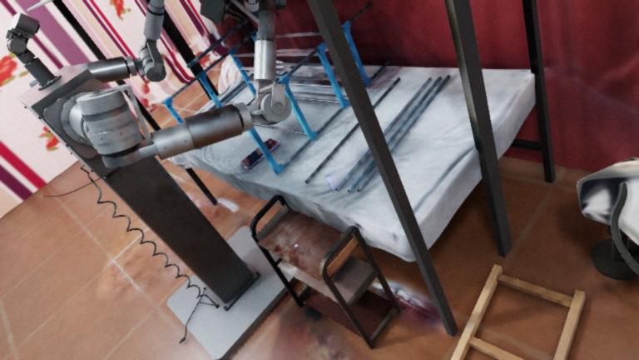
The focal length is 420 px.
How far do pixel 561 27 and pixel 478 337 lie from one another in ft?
2.96

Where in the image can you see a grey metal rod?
(315,171)

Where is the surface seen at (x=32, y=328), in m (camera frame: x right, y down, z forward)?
(-1.479, 0.766, 2.161)

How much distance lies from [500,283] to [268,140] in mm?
952

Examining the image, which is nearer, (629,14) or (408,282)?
(629,14)

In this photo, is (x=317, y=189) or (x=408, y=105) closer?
(x=317, y=189)

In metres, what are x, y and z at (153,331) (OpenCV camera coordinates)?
(-0.707, 0.643, 1.784)

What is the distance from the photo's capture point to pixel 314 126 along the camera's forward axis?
157.3cm

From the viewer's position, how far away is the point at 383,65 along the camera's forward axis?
1.68 m

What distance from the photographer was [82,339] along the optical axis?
193.4 cm

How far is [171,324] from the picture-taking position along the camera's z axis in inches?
69.60

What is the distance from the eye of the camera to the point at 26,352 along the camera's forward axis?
2040 millimetres

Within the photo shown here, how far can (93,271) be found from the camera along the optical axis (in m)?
2.33

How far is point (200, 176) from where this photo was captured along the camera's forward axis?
263.2 cm

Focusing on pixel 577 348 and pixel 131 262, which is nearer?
pixel 577 348

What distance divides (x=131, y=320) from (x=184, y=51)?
1.28m

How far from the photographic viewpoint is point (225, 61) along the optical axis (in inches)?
100.25

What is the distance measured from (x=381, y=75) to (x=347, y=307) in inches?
36.35
